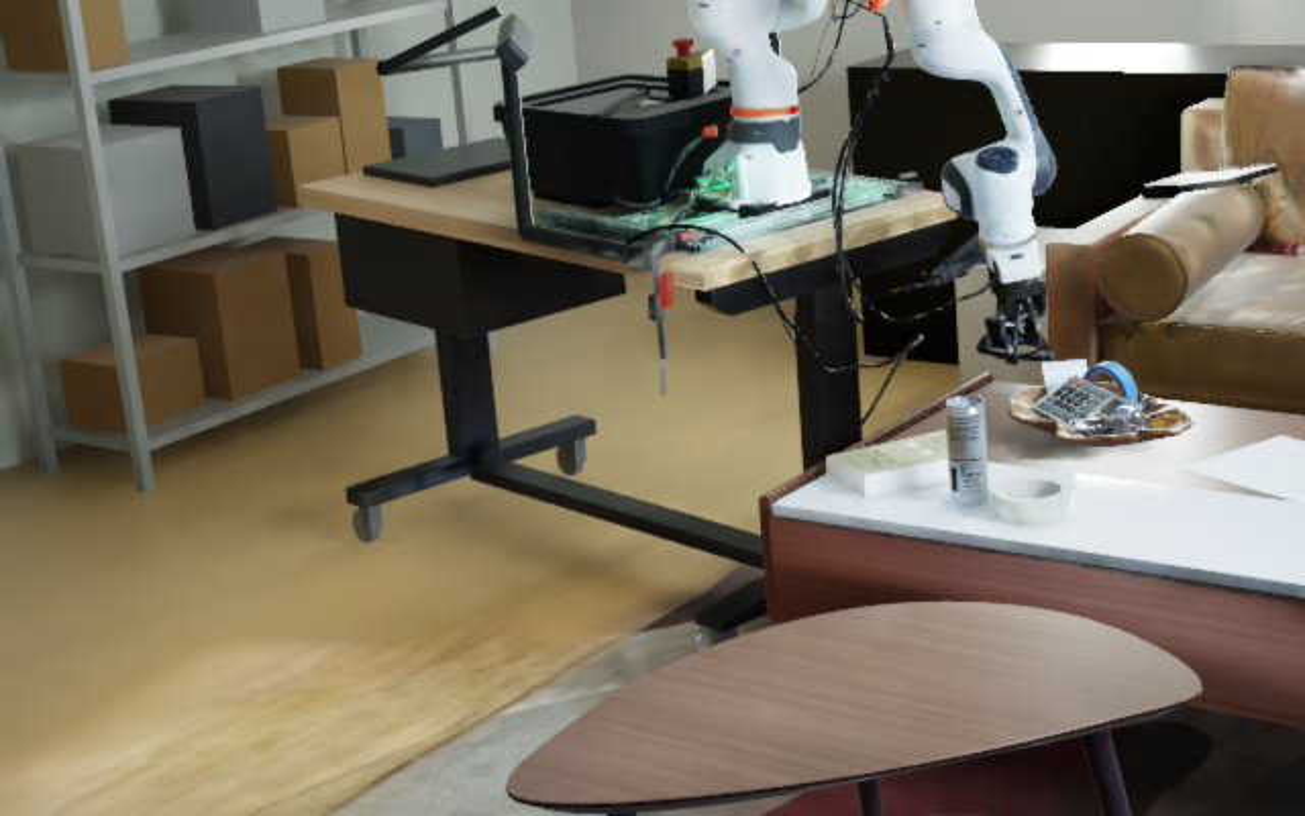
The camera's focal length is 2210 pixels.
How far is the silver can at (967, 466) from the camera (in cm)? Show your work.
Real size: about 16.3 cm
Edges: (964, 396), (969, 507)
Apparent size = sqrt((969 - 964)^2 + (507 - 396)^2) = 111 px
Depth = focal length * real size / apparent size = 2210 * 16.3 / 111 = 324.5 cm
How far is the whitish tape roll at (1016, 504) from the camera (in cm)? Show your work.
Real size: about 11.4 cm
Edges: (993, 500), (1074, 500)
Apparent size = 1074 - 993 = 81 px
Depth = focal length * real size / apparent size = 2210 * 11.4 / 81 = 311.0 cm
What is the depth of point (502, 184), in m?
4.249
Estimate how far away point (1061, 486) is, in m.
3.187
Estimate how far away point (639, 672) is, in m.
3.793
